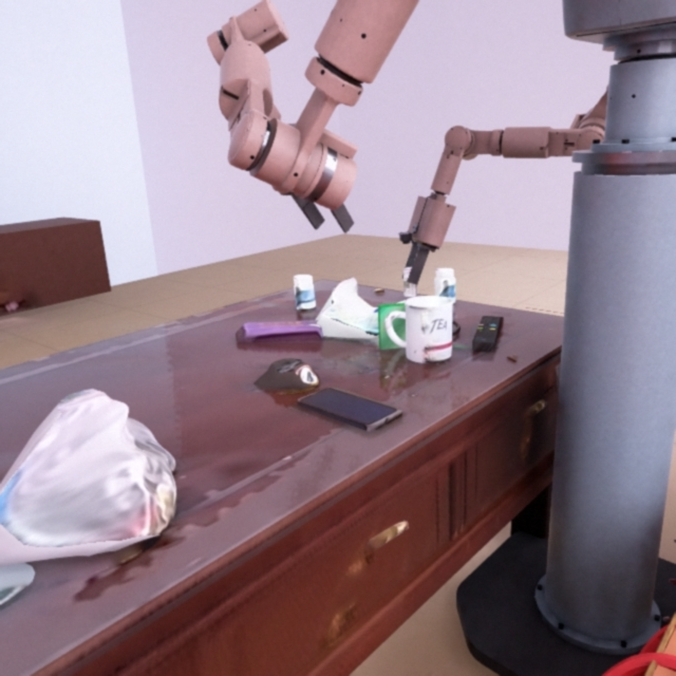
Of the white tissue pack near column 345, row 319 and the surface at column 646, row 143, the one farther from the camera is the white tissue pack near column 345, row 319.
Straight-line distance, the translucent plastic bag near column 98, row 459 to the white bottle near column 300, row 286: 0.828 meters.
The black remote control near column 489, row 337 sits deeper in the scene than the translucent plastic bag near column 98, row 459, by 0.488 meters.
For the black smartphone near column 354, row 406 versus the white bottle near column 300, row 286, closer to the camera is the black smartphone.
